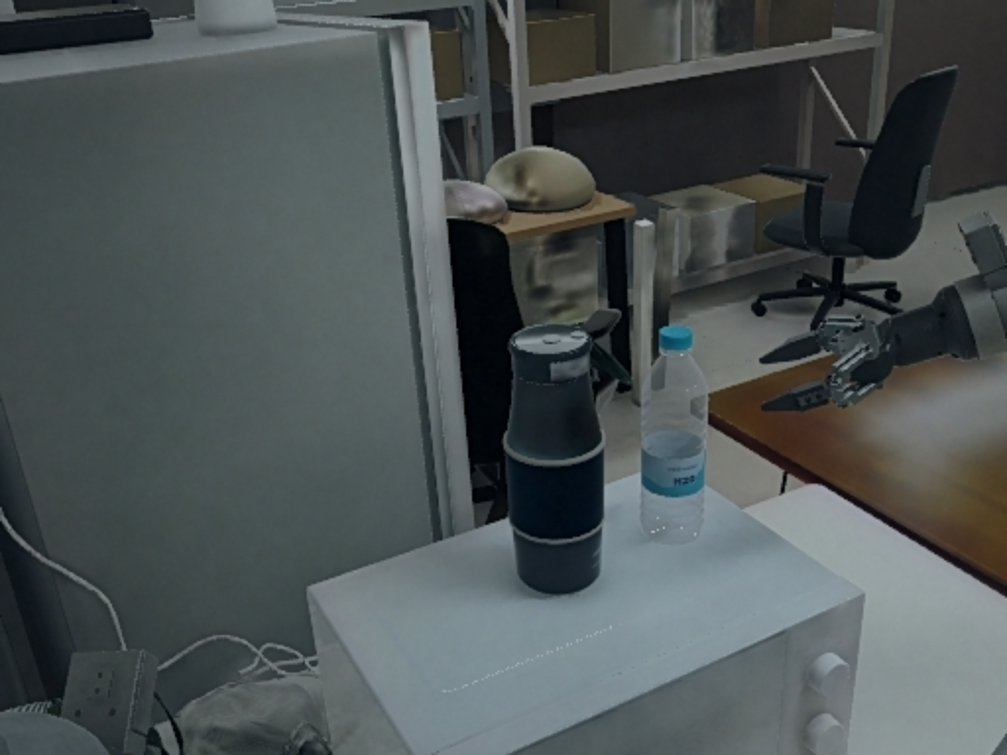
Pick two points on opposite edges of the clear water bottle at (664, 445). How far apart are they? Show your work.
Physical size ≈ 6.4 cm
Endpoints: (641, 445), (706, 446)
Apparent size = √((706 − 641)² + (446 − 445)²) = 65 px
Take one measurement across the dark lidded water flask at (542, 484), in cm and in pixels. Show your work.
Physical size ≈ 9.0 cm
Endpoints: (507, 486), (603, 481)
Apparent size = √((603 − 507)² + (486 − 481)²) = 96 px
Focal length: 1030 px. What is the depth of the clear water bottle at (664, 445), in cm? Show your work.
Distance from the camera = focal length × physical size ÷ apparent size = 1030 × 6.4 ÷ 65 = 101.4 cm
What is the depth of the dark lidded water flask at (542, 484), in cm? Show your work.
Distance from the camera = focal length × physical size ÷ apparent size = 1030 × 9.0 ÷ 96 = 96.6 cm
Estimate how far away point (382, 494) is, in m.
1.39
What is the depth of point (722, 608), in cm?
96.4
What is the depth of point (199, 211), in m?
1.12
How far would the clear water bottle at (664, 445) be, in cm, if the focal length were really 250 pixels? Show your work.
Distance from the camera = focal length × physical size ÷ apparent size = 250 × 6.4 ÷ 65 = 24.6 cm
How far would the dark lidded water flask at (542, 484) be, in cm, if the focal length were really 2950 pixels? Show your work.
Distance from the camera = focal length × physical size ÷ apparent size = 2950 × 9.0 ÷ 96 = 276.6 cm
